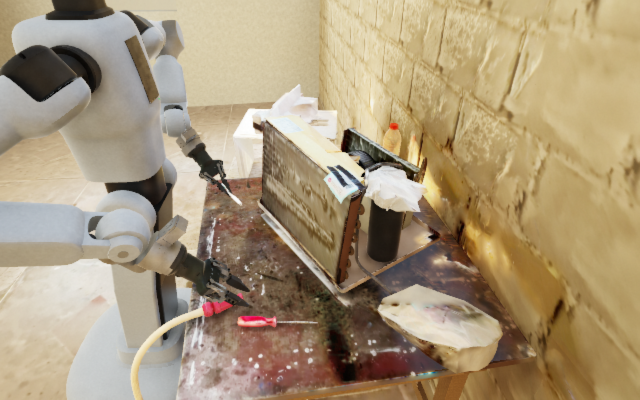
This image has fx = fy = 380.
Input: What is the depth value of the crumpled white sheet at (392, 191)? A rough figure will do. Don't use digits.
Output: Eighty-five centimetres
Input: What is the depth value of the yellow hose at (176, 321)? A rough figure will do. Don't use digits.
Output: Eighty-nine centimetres
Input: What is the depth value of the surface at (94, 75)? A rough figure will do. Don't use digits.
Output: Seventy-six centimetres
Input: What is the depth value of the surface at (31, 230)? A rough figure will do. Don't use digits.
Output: Sixty-two centimetres
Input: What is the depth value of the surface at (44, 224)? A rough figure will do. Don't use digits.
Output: Sixty-four centimetres
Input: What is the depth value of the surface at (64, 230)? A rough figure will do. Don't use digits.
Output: Sixty-five centimetres
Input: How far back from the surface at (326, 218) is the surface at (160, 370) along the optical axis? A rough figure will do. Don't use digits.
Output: Thirty-eight centimetres
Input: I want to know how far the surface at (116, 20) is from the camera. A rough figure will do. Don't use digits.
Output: Eighty-three centimetres
